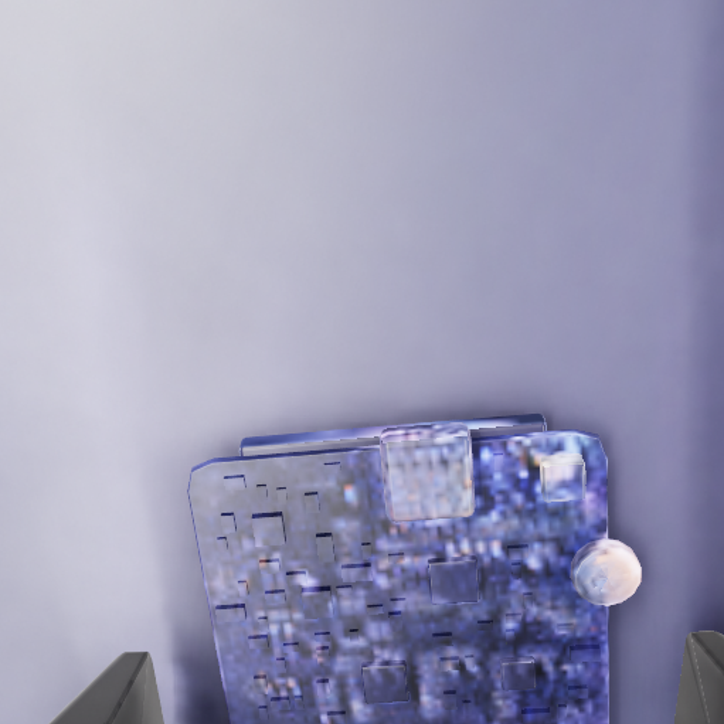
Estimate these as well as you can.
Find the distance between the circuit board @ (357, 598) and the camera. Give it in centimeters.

Looks like 11.1 cm.

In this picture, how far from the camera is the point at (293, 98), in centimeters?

About 9.8 cm.

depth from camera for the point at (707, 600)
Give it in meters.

0.116 m, roughly.

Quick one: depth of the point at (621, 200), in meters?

Looks like 0.101 m.

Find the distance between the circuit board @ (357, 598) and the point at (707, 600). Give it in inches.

Estimated: 1.5 in.

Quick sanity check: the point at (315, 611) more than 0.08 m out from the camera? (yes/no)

yes

